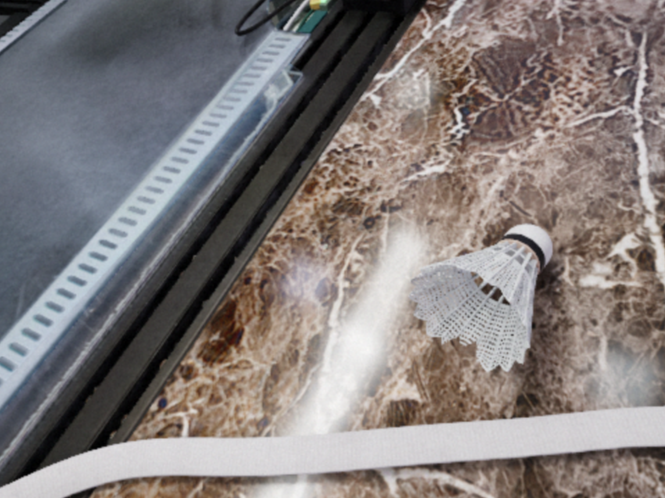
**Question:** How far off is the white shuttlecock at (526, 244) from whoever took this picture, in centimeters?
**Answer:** approx. 26.7 centimeters

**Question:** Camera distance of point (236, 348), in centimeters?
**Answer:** approx. 30.0 centimeters

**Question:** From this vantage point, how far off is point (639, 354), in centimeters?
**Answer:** approx. 25.0 centimeters

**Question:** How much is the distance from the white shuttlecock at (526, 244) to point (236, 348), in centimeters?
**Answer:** approx. 16.9 centimeters

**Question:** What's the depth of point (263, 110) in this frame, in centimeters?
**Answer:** approx. 42.9 centimeters

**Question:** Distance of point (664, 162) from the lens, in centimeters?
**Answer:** approx. 31.3 centimeters

